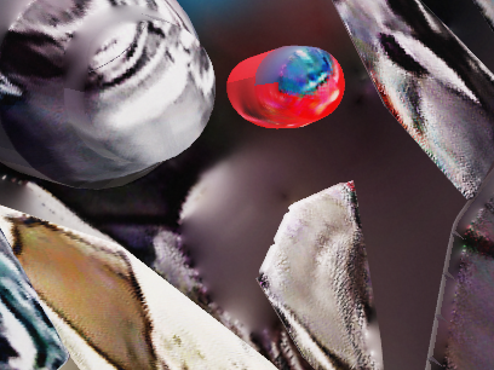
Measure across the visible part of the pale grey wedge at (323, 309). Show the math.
Actual span ≈ 5.3 cm
Endpoints: (279, 317), (373, 301)
Span in the image = √((373 − 279)² + (317 − 301)²) = 95 px
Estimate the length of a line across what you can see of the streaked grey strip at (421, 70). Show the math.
Actual span ≈ 6.2 cm
Endpoints: (383, 104), (458, 39)
Span in the image = √((458 − 383)² + (104 − 39)²) = 99 px
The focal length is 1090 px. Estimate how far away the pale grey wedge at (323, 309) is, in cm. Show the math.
Depth = focal length × actual span ÷ span in the image = 1090 × 5.3 ÷ 95 = 60.8 cm
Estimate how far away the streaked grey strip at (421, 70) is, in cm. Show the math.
Depth = focal length × actual span ÷ span in the image = 1090 × 6.2 ÷ 99 = 68.3 cm
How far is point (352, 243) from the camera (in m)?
0.63
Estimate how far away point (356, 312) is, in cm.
60.4
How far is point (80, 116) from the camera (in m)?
0.62
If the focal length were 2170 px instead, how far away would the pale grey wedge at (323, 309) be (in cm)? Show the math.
Depth = focal length × actual span ÷ span in the image = 2170 × 5.3 ÷ 95 = 121.1 cm
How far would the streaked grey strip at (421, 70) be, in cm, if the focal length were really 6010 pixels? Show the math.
Depth = focal length × actual span ÷ span in the image = 6010 × 6.2 ÷ 99 = 376.4 cm
